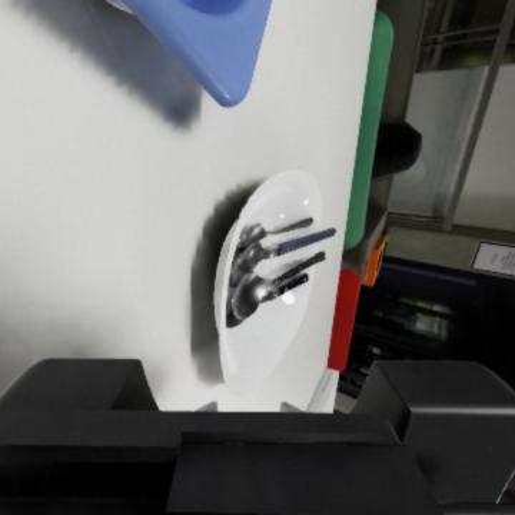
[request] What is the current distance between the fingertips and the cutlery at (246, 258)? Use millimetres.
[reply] 152 mm
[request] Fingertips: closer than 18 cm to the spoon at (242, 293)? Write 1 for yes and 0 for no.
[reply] 1
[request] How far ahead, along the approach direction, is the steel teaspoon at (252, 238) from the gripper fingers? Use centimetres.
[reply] 15.6 cm
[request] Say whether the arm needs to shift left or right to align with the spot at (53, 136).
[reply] left
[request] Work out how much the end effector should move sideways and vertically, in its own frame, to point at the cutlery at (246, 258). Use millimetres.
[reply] left by 1 mm / up by 23 mm
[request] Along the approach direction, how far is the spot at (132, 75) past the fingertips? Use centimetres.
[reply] 6.3 cm
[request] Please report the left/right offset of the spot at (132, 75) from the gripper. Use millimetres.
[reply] left by 62 mm
